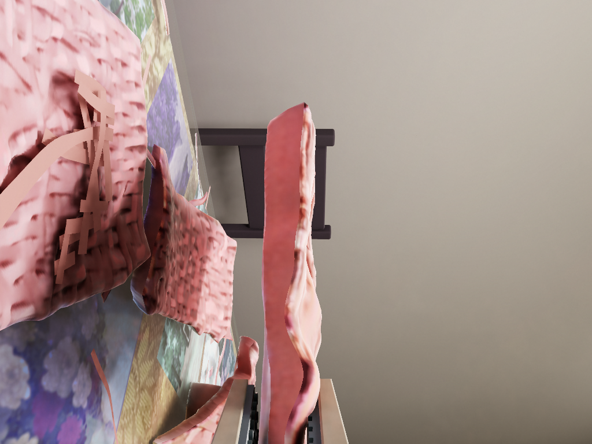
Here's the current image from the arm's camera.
Distance and direction, both horizontal and vertical, from the gripper's aim to the surface at (x=3, y=282) in inches?
Answer:
Left: 3.4 in, up: 1.4 in.
In which direction and by how much should the end effector translate sideways to align with the pink textured mat at (x=186, y=258) in inches?
Answer:
Left: 3.1 in.
offset fingertips→the surface at (x=76, y=27), gripper frame, all three axes
Measure in inches.
Answer:
Left: 3.3 in, up: 4.6 in, forward: 3.4 in.
If we only count the gripper's forward direction, how far is the surface at (x=3, y=282) from the fingertips in inches?
Answer:
0.7 in.
Quick one: lateral offset from the jaws to the surface at (x=3, y=89) in inches?
Answer:
Left: 3.3 in.
How far is the surface at (x=3, y=89) displaced vertically from the end effector's aim, in the end effector frame in inches?
Answer:
Up: 3.6 in.
With 4 in more along my pointing direction, would I still be short of the pink textured mat at (x=186, y=258)?
Answer:
Yep.
